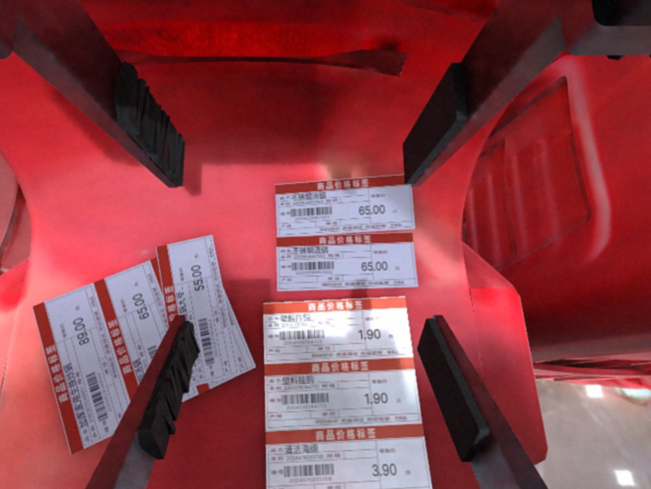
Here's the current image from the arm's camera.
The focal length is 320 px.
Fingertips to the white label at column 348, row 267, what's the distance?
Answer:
90 mm.
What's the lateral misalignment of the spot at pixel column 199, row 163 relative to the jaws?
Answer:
74 mm left.
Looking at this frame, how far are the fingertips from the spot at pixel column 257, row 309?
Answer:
83 mm.
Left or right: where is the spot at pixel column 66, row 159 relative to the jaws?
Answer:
Left.
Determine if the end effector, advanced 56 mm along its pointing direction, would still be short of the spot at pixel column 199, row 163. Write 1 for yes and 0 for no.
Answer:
1
